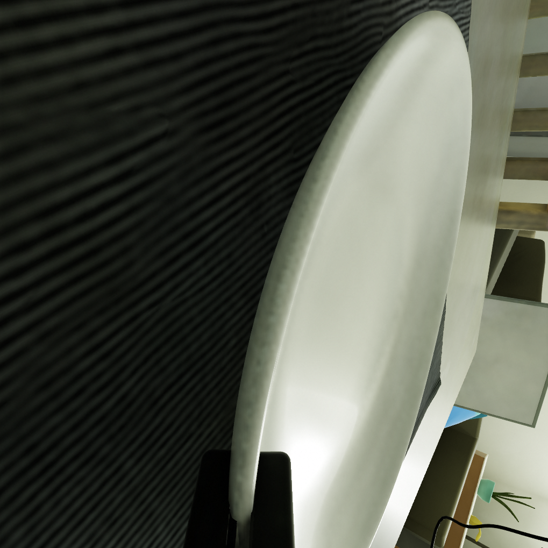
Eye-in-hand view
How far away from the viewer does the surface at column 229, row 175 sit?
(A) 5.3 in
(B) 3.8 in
(B)
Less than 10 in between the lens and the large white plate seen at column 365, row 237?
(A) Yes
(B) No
(A)
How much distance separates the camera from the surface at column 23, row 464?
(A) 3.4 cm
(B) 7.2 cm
(B)
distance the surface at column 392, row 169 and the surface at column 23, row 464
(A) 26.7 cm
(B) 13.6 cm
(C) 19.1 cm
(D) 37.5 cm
(B)
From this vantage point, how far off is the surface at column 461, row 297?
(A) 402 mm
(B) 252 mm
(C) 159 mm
(A)
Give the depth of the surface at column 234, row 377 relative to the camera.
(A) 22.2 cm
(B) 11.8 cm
(B)
